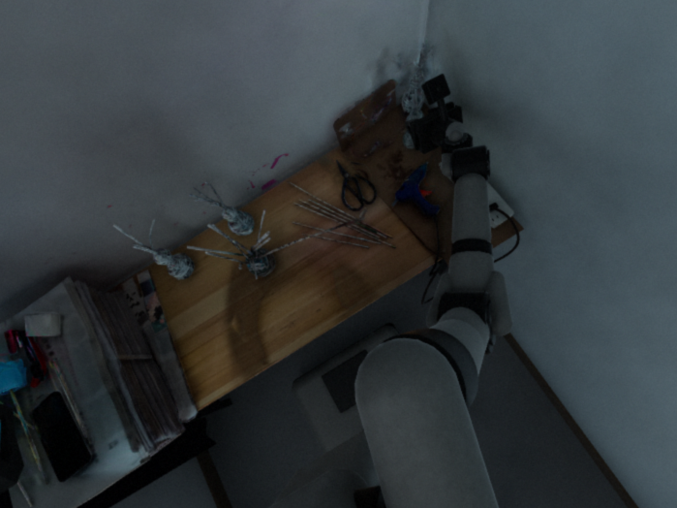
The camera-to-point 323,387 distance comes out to 51.7 inches.
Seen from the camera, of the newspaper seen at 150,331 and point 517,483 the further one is point 517,483.
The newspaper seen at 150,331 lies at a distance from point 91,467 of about 12.0 inches.
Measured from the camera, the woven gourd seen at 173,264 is 33.6 inches away.
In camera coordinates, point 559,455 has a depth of 52.1 inches.
